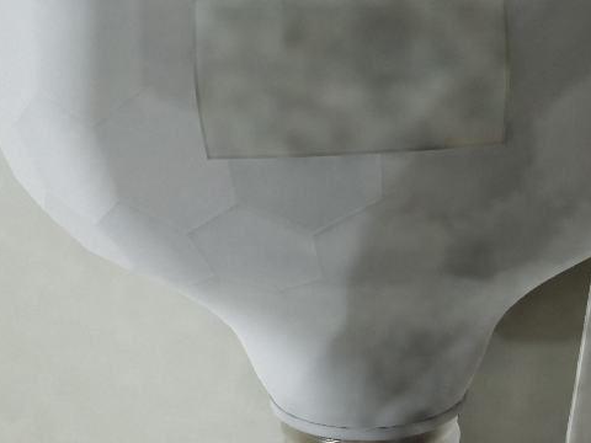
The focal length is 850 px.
1. Which is more close to camera, the surface at (117,95) or the surface at (426,321)?
The surface at (117,95).
2. The surface at (90,28) is how far from the camera (millimeters)?
76 mm.
3. So how far is the surface at (584,224) from the surface at (473,121) (millimeters)?
21 mm.
4. Of the two, the surface at (473,121) and the surface at (44,233), which one is farther back?
The surface at (44,233).
5. Estimate the distance from the camera to the surface at (357,235). (Unit: millimeters)
77 mm.
